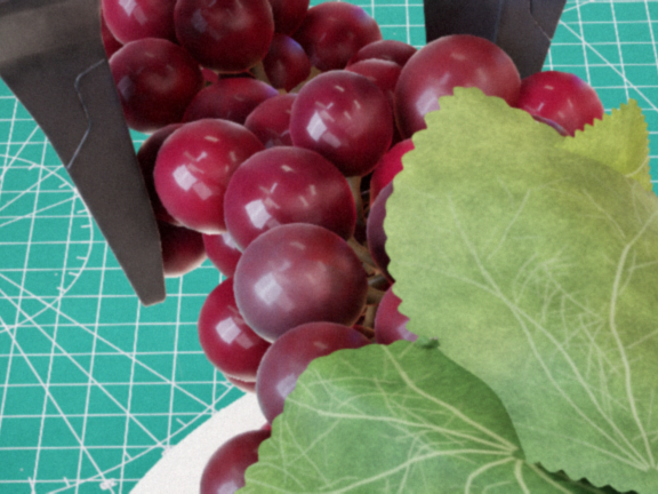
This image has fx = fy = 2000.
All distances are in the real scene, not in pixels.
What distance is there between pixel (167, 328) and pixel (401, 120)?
8.0 in.

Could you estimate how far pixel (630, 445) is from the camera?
9.4 in.

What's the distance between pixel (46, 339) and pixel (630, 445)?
10.8 in.

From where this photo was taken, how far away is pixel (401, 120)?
11.8 in.

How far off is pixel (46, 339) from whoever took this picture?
19.3 in.

